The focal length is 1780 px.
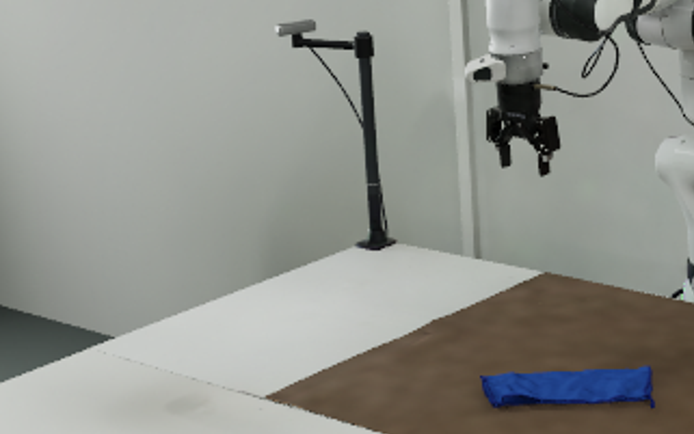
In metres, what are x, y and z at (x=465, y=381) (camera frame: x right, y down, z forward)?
(0.208, 0.289, 3.114)

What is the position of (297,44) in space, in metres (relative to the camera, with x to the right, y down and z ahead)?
(-0.106, -0.375, 3.891)

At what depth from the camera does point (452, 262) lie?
3779 mm

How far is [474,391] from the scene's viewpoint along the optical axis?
3062 mm

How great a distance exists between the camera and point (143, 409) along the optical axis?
123.02 inches

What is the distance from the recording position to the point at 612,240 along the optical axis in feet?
13.91

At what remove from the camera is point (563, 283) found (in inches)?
140.89

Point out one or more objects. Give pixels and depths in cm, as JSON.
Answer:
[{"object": "blue towel", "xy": [509, 389], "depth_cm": 300.4}]

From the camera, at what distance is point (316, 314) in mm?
3528

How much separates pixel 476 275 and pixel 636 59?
73.0cm

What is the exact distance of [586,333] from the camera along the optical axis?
10.799 ft

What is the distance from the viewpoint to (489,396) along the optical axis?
9.776ft
